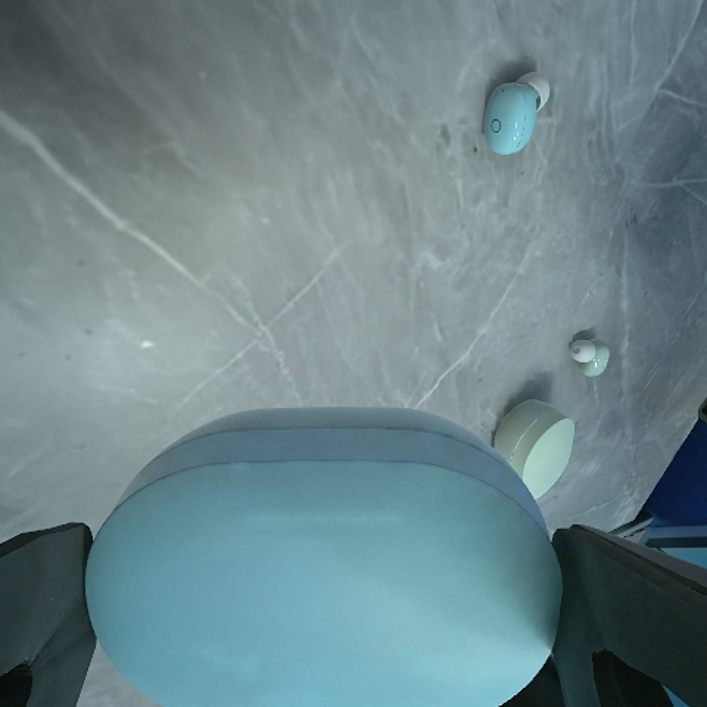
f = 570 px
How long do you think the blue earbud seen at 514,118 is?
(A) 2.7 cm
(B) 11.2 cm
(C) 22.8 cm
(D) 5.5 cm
A
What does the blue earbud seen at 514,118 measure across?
1.6 cm
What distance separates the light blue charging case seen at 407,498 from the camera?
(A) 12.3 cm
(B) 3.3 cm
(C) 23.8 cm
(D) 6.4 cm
D
